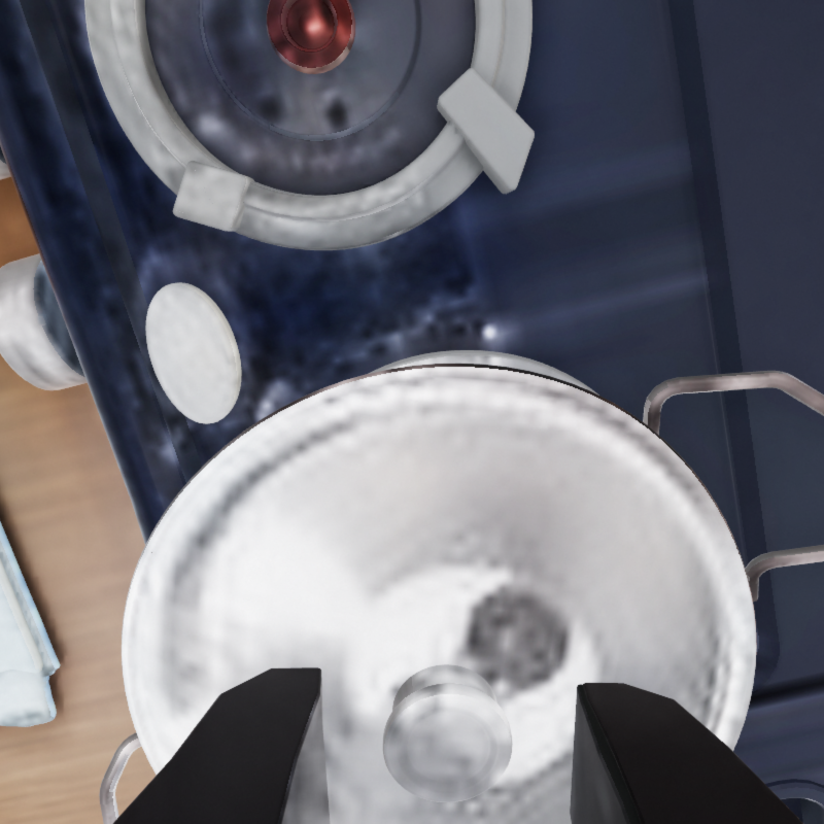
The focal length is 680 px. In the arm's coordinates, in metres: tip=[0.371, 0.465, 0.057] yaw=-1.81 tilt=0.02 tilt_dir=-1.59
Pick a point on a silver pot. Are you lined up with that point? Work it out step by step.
Silver pot: pixel (815, 403)
Spot straight below the gripper: (446, 718)
Gap right in the image: about 0.052 m
Gap up in the image: about 0.043 m
Image right, in the arm's axes = (cos(yaw), sin(yaw)) = (cos(-1.81), sin(-1.81)) = (-0.237, -0.972)
Image up, in the arm's axes = (-sin(yaw), cos(yaw)) = (0.972, -0.237)
Move = gap right * image right + gap up * image up = 0.052 * (-0.237, -0.972) + 0.043 * (0.972, -0.237) = (0.029, -0.061) m
Target = tip + move = (0.371, 0.465) + (0.029, -0.061) = (0.400, 0.404) m
Distance to move = sqrt(0.029^2 + (-0.061)^2) = 0.068 m
Lined up (within 0.02 m)? 0.068 >= 0.02, so no
